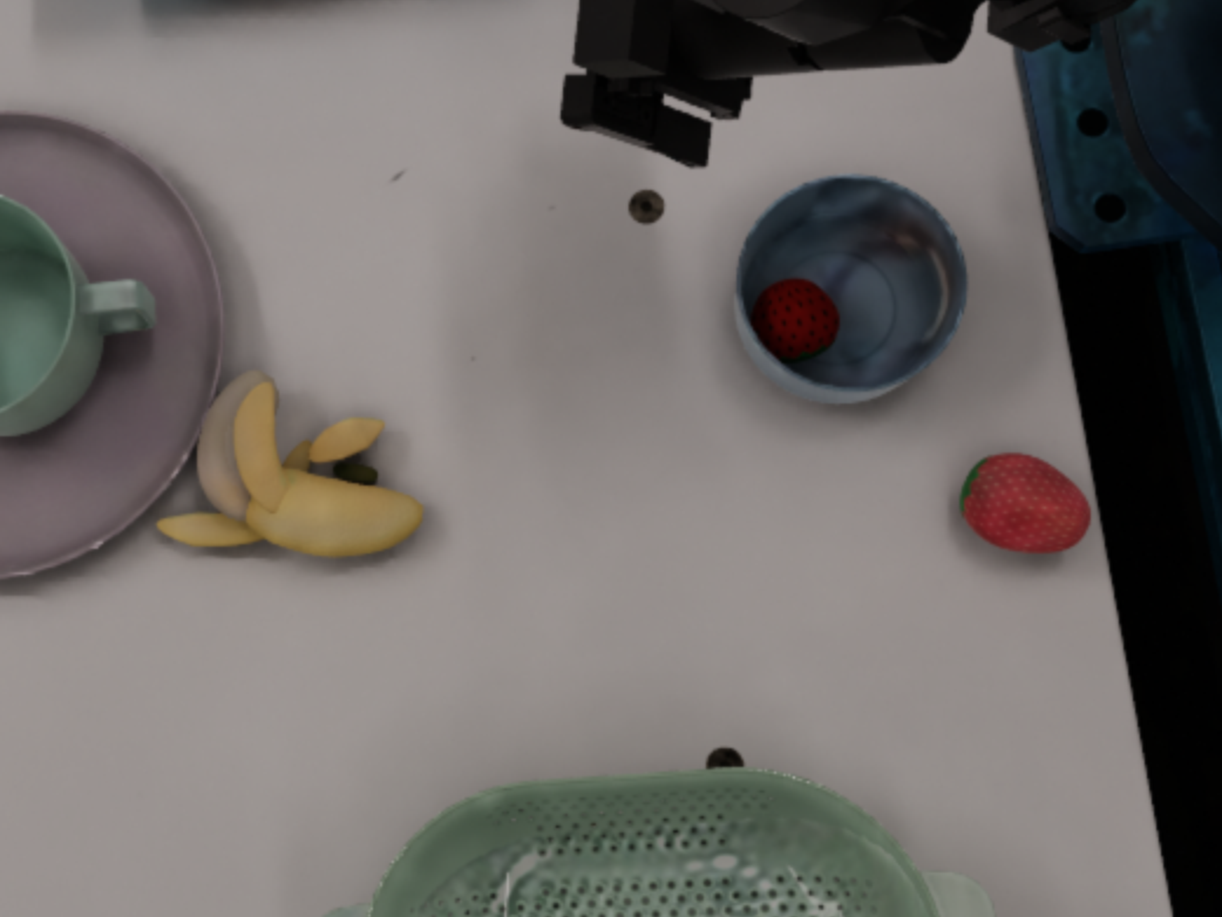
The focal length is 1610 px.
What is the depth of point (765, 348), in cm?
80.9
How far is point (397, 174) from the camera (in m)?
0.907
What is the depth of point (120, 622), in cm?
88.5
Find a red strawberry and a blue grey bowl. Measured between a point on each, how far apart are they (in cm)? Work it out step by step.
Red strawberry: pixel (786, 308), depth ~ 82.3 cm
Blue grey bowl: pixel (883, 294), depth ~ 85.8 cm
Gap across the image ~ 6.1 cm
Depth gap = 85.8 - 82.3 = 3.5 cm
Straight-line distance = sqrt(gap across the image**2 + depth gap**2) = sqrt(6.1**2 + 3.5**2) = 7.0 cm
